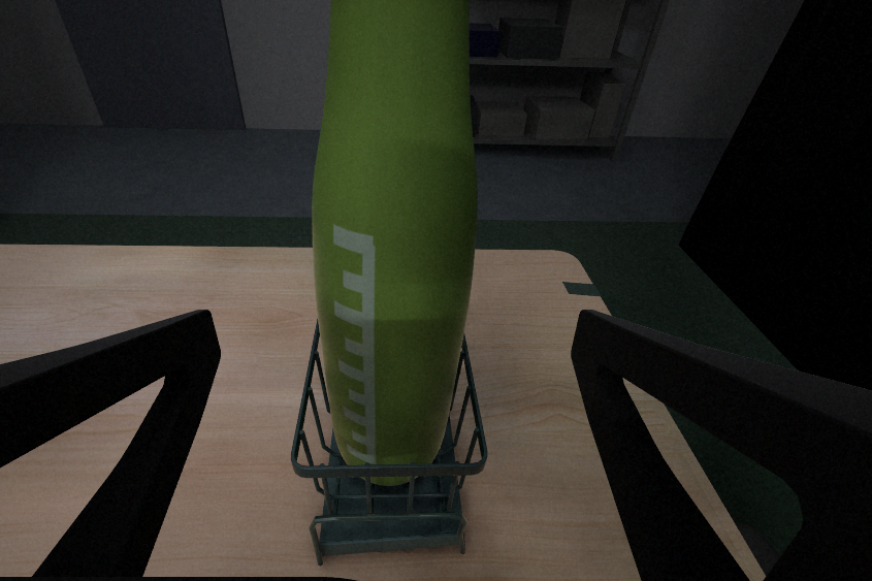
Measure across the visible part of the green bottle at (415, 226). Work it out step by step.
Physical span ≈ 6.1 cm
Edge pixels: (312, 226), (476, 226)
Span in pixels = 476 − 312 = 164 px
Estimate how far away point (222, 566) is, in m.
0.254
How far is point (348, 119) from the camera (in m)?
0.134
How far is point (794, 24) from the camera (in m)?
1.365
